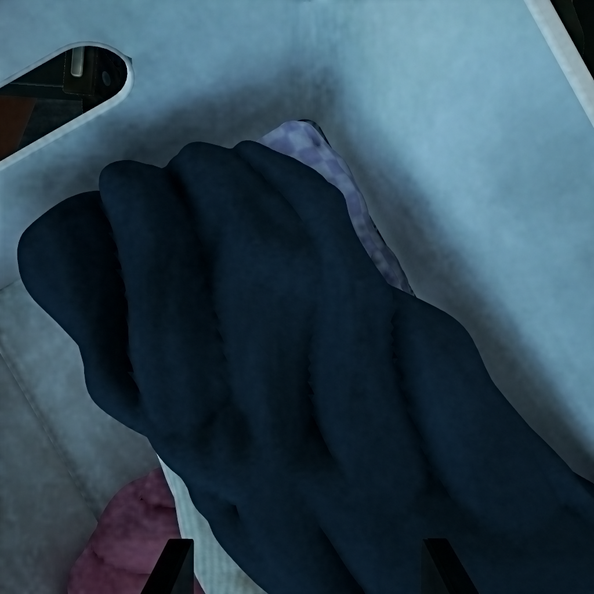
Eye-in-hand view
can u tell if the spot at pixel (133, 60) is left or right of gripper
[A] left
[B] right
A
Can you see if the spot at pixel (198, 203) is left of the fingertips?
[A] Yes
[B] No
A
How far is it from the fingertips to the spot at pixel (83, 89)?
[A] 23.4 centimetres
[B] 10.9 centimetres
A
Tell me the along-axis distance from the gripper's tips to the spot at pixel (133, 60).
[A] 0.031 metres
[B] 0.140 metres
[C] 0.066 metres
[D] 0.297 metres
A
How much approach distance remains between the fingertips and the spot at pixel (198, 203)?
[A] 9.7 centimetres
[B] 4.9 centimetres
B
